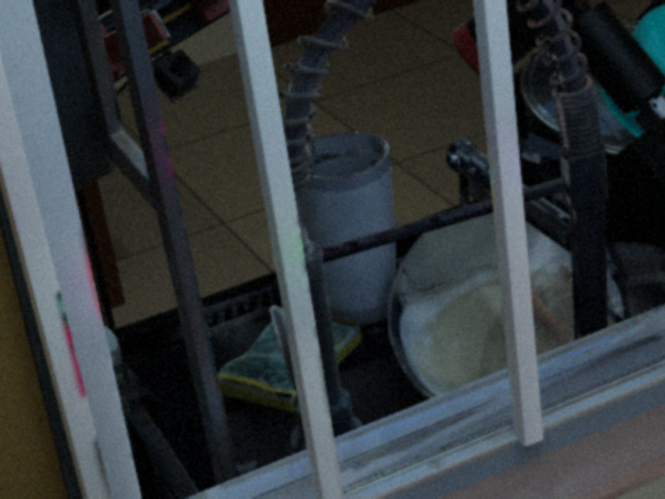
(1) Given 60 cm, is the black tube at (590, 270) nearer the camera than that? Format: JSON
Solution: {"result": false}
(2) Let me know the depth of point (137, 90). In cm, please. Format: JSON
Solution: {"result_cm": 83}
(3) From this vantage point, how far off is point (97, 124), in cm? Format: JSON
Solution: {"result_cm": 96}
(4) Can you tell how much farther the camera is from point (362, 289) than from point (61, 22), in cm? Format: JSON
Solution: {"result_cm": 56}
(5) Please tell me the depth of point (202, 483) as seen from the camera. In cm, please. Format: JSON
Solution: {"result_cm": 123}
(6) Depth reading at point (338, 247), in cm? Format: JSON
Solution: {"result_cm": 100}
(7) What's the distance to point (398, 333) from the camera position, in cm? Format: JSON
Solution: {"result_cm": 145}
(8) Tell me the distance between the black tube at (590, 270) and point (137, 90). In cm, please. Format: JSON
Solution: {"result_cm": 39}
